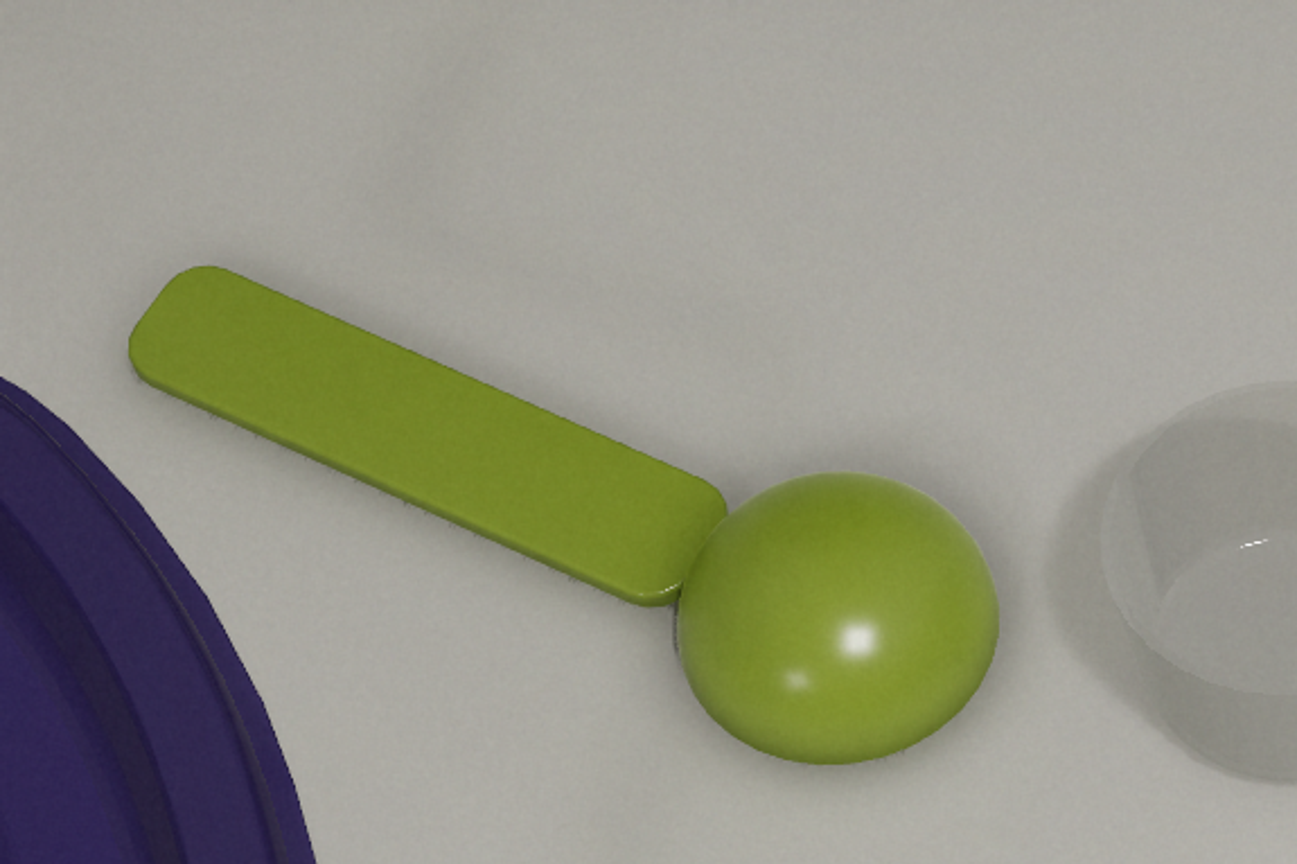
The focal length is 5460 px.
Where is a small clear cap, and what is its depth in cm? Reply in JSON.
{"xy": [1264, 601], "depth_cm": 56.6}
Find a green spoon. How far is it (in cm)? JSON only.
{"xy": [903, 598], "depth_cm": 55.9}
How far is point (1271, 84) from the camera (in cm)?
60.4
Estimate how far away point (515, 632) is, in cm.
57.7
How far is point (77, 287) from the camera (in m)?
0.61
